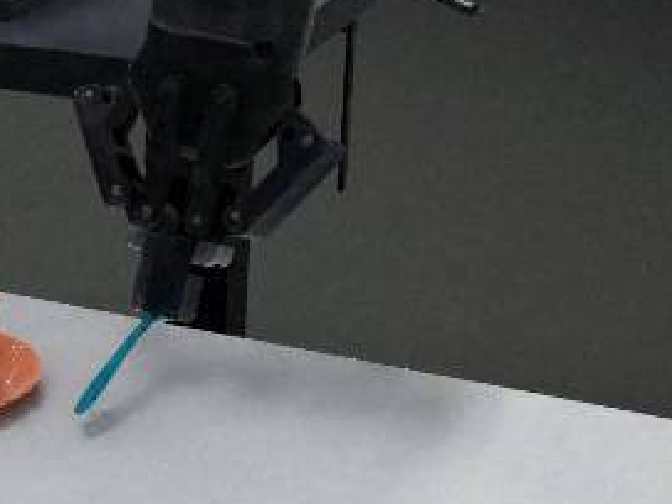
**Using depth, how far is point 329,300 from point 315,428? In m, please.**
Roughly 1.85 m.

**Using depth, how far is point 72,255 from point 586,423? In m, please.**
Roughly 2.00 m.

**Using depth, how far is point 349,258 from point 72,300? In m, please.**
Roughly 0.47 m.

**Let me know the depth of point 586,423. In m, please.**
The depth is 0.80 m.

**From the viewpoint of this shot, is point 72,302 under 1 m away? (yes/no)**
No

